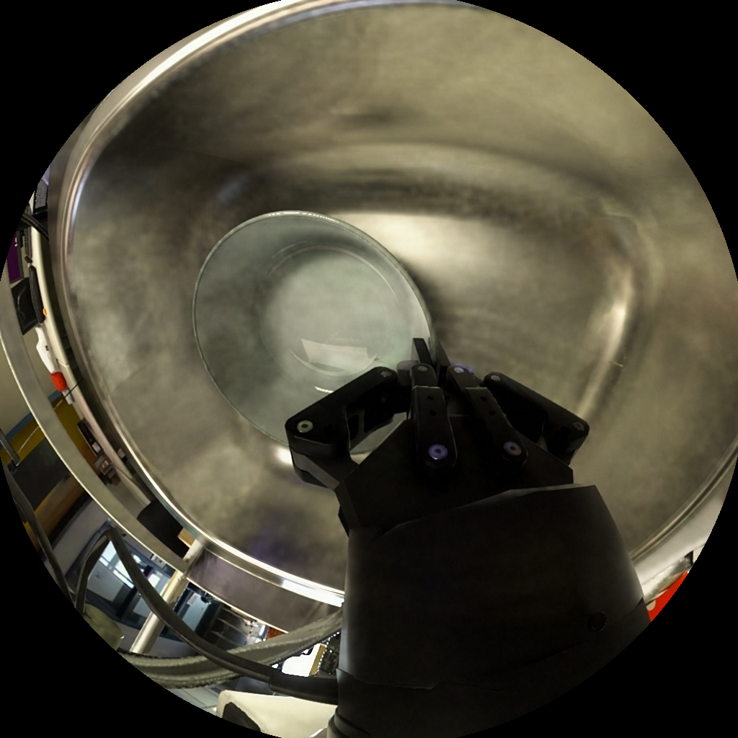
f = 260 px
Question: Of the point at 455,342 and the point at 165,527, which lies nearer to the camera?
Answer: the point at 455,342

Question: Give me the depth of the point at 164,318.
Answer: 17.3 centimetres

Question: Judge whether the point at 179,329 lies more than 8 centimetres away from the camera.
Answer: yes

Question: What depth does the camera see the point at 605,435 at?
Answer: 15.8 centimetres

Question: camera to the point at 488,291 distance pls
Answer: 17.5 centimetres

